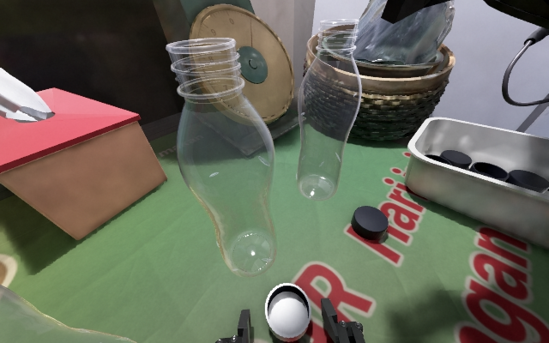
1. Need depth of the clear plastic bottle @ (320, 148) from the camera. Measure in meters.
0.225 metres
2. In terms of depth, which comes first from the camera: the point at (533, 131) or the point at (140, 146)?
the point at (140, 146)
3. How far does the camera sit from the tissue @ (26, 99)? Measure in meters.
0.233 metres
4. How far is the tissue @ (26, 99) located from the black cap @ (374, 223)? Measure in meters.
0.443 metres
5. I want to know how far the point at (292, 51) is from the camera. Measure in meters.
0.656 metres
